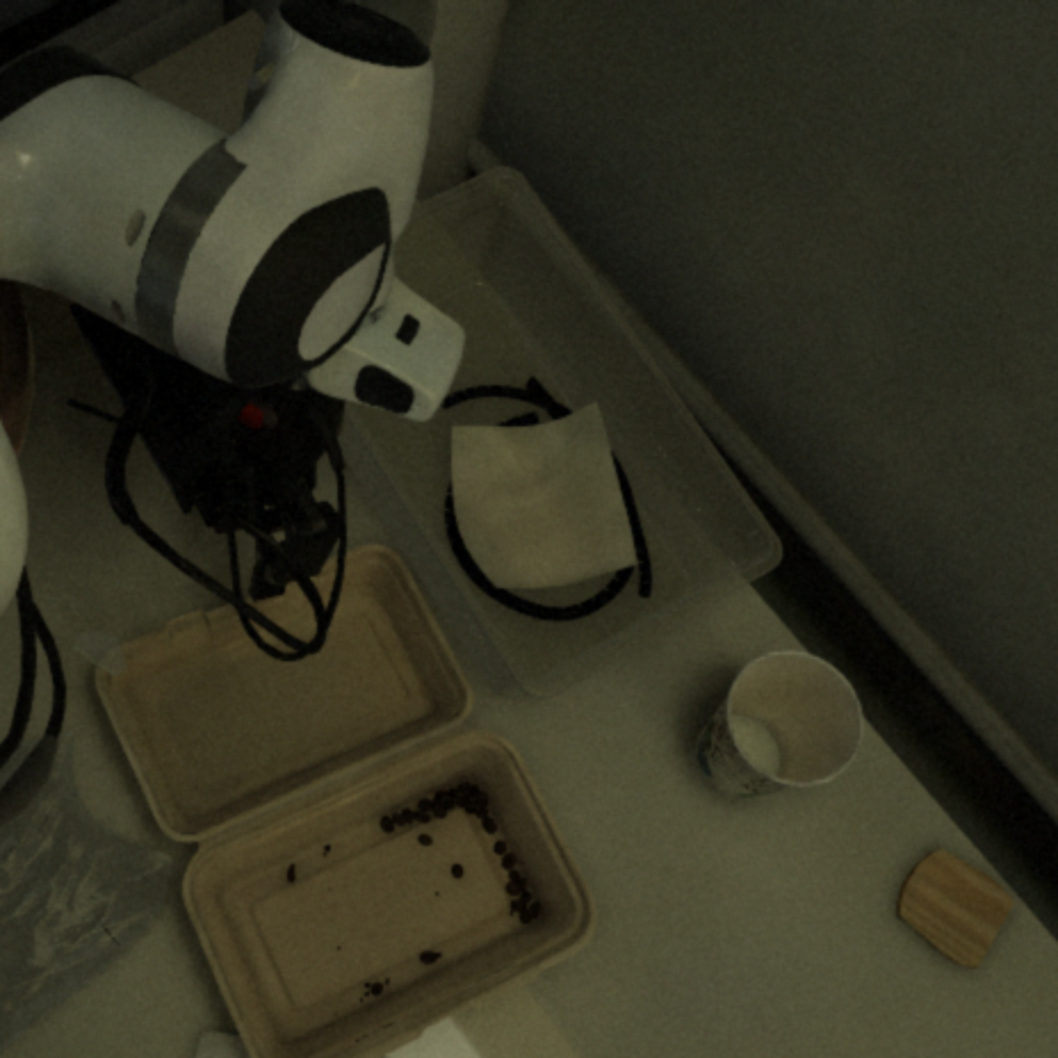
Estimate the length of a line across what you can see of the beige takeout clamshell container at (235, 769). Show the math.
Actual size ≈ 22.5 cm
Edges: (182, 884), (490, 732)
Apparent size = √((490 - 182)² + (884 - 732)²) = 343 px
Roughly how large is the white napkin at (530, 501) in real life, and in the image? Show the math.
Actual size ≈ 12.1 cm
Edges: (456, 516), (620, 483)
Apparent size = √((620 - 456)² + (516 - 483)²) = 167 px
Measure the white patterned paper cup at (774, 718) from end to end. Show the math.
Actual size ≈ 8.6 cm
Edges: (762, 654), (788, 788)
Apparent size = √((788 - 762)² + (788 - 654)²) = 136 px
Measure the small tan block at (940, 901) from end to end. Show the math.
Actual size ≈ 7.0 cm
Edges: (905, 880), (996, 934)
Apparent size = √((996 - 905)² + (934 - 880)²) = 106 px
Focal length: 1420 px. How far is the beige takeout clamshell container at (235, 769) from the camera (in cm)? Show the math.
Distance from the camera = focal length · actual size / apparent size = 1420 · 22.5 / 343 = 93.1 cm
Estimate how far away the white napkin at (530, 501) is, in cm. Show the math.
Distance from the camera = focal length · actual size / apparent size = 1420 · 12.1 / 167 = 102.9 cm
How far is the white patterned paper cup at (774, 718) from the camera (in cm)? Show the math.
Distance from the camera = focal length · actual size / apparent size = 1420 · 8.6 / 136 = 89.8 cm
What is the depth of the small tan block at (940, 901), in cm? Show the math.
Distance from the camera = focal length · actual size / apparent size = 1420 · 7.0 / 106 = 93.8 cm
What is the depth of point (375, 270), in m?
0.633
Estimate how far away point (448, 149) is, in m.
1.119
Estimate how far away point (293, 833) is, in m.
0.922
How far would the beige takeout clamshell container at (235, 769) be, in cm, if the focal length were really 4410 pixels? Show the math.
Distance from the camera = focal length · actual size / apparent size = 4410 · 22.5 / 343 = 289.3 cm
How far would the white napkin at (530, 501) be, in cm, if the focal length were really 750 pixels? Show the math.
Distance from the camera = focal length · actual size / apparent size = 750 · 12.1 / 167 = 54.3 cm
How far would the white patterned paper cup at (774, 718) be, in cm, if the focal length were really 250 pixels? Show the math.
Distance from the camera = focal length · actual size / apparent size = 250 · 8.6 / 136 = 15.8 cm
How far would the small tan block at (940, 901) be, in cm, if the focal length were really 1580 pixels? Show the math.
Distance from the camera = focal length · actual size / apparent size = 1580 · 7.0 / 106 = 104.3 cm
